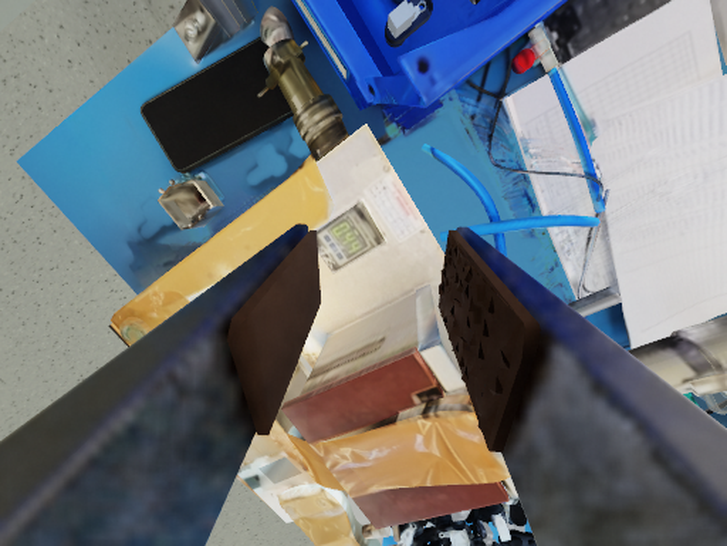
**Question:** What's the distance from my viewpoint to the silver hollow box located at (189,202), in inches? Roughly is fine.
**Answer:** 13 in.

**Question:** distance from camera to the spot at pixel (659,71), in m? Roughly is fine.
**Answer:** 0.31 m.

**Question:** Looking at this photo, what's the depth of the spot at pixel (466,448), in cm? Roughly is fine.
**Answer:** 13 cm.

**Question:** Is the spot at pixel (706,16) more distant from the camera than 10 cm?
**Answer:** Yes.

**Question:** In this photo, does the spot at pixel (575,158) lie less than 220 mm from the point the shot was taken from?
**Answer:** No.

